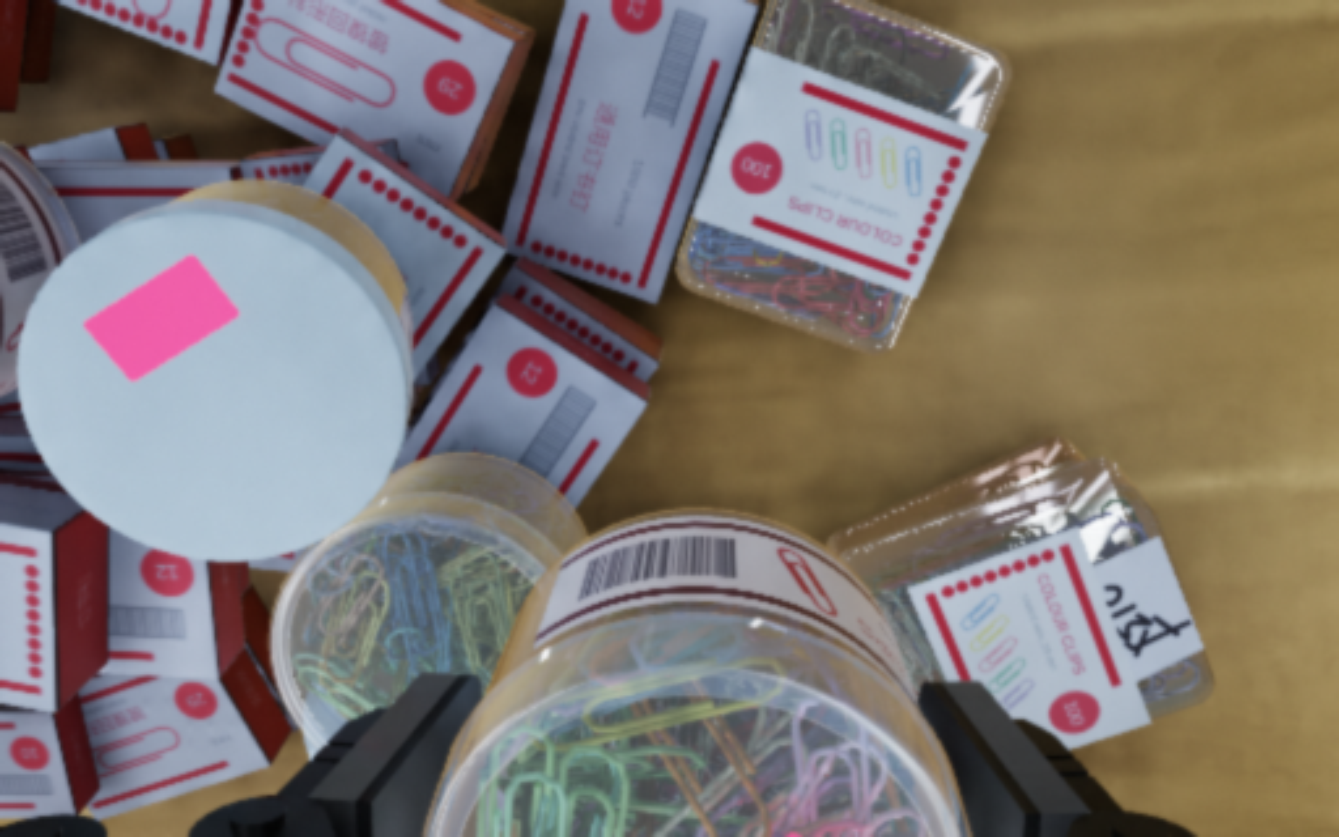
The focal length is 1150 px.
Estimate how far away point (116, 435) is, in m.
0.186
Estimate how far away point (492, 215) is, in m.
0.271
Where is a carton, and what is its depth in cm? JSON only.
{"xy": [435, 275], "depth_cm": 22.7}
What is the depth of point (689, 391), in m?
0.283
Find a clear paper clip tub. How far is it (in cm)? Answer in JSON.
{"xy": [741, 579], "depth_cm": 13.2}
